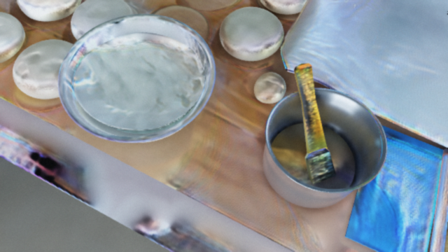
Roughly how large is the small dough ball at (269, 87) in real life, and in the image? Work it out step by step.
Real span ≈ 4.7 cm
Opposite edges: (254, 87), (286, 87)
Span in the image = 286 − 254 = 32 px
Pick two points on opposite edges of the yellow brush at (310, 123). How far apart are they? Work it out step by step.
Real span ≈ 14.7 cm
Opposite edges: (297, 65), (323, 180)
Span in the image = √((323 − 297)² + (180 − 65)²) = 118 px
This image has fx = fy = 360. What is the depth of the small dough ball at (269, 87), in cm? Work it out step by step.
Depth = focal length × real span ÷ span in the image = 360 × 4.7 ÷ 32 = 52.9 cm
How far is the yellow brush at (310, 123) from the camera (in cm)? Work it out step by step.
Depth = focal length × real span ÷ span in the image = 360 × 14.7 ÷ 118 = 44.8 cm
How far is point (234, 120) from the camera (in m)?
0.513
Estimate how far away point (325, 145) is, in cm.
45.0
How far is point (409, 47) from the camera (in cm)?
52.9
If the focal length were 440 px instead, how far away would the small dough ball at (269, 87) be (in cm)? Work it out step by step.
Depth = focal length × real span ÷ span in the image = 440 × 4.7 ÷ 32 = 64.6 cm
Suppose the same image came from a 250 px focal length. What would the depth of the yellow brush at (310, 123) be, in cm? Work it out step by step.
Depth = focal length × real span ÷ span in the image = 250 × 14.7 ÷ 118 = 31.1 cm
